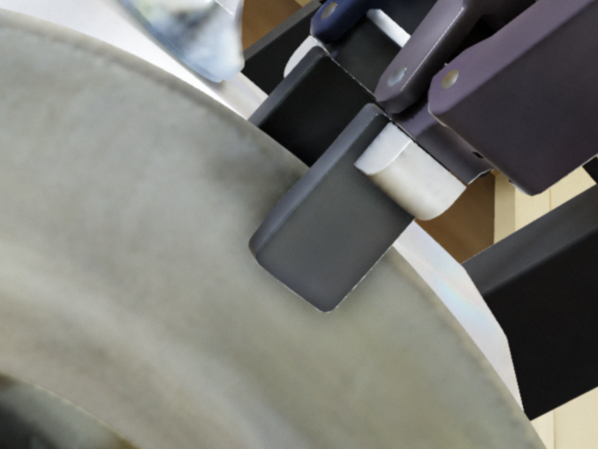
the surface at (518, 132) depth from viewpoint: 30.2 cm
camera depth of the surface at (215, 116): 33.7 cm
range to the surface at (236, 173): 34.6 cm
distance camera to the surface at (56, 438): 33.6 cm
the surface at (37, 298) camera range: 34.2 cm
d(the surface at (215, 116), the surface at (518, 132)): 6.6 cm
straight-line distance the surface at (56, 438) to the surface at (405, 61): 10.1 cm
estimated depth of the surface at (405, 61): 32.2 cm
